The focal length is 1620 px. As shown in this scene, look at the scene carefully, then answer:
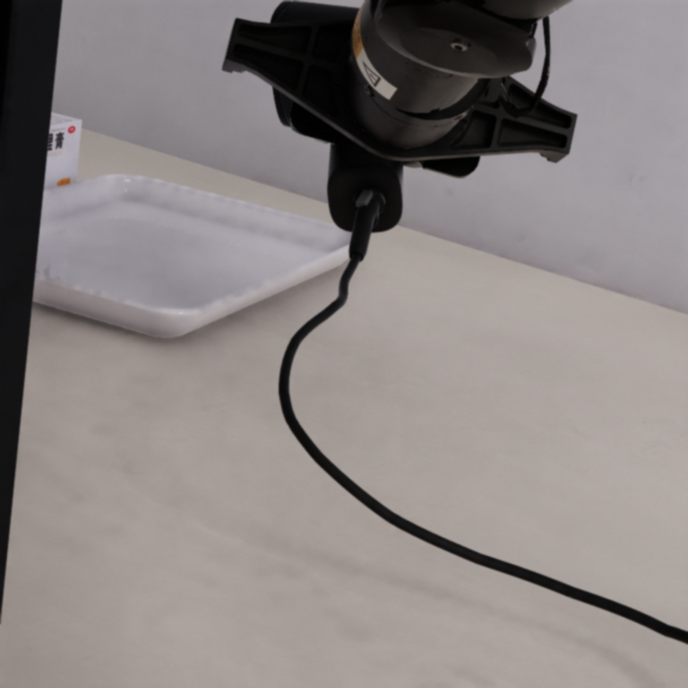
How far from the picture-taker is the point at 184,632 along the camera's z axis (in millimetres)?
546

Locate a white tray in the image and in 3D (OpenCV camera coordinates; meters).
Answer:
[98, 270], at (-0.140, -0.042, 0.922)

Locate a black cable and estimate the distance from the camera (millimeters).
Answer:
(535, 578), 580 millimeters

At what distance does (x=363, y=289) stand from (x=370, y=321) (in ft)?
0.211

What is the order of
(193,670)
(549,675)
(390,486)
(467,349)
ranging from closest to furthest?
(193,670)
(549,675)
(390,486)
(467,349)

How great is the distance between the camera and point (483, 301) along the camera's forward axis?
39.53 inches

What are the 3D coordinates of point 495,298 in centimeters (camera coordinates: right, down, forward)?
(9.5, -2.8, 101.5)

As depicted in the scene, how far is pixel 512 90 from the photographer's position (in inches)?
29.51

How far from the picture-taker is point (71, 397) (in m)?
0.738

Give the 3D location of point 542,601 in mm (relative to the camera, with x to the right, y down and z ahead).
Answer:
(75, 97, 611)

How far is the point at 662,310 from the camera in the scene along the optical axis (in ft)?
3.447

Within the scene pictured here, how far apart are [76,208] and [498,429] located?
1.238ft

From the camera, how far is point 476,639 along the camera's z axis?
0.573m

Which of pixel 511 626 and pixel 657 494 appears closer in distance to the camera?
pixel 511 626

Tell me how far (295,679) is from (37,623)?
0.088 meters

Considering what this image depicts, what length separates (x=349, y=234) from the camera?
1.042m

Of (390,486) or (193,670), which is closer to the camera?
(193,670)

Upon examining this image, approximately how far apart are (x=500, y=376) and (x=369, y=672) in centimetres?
34.7

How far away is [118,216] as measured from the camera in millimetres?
1046
